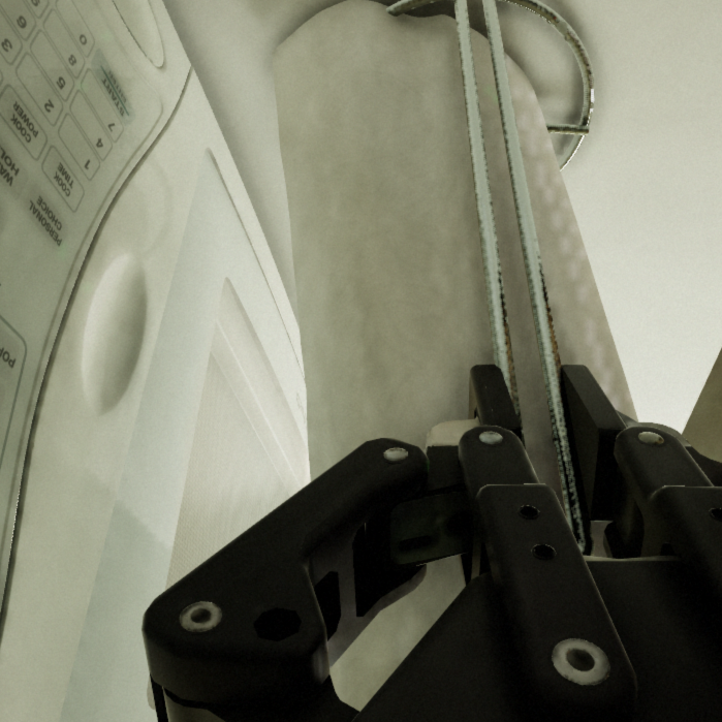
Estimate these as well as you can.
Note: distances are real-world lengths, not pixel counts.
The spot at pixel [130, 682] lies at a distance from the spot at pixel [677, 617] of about 16.7 centimeters.
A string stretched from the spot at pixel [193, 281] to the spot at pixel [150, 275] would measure 4.1 centimeters.
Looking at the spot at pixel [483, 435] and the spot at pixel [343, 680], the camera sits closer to the spot at pixel [483, 435].
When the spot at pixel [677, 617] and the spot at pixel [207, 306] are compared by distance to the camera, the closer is the spot at pixel [677, 617].
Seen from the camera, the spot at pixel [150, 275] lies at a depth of 23.2 centimeters.
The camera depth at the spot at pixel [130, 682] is 19.7 centimeters.
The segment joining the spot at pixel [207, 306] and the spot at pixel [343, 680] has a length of 16.6 centimeters.
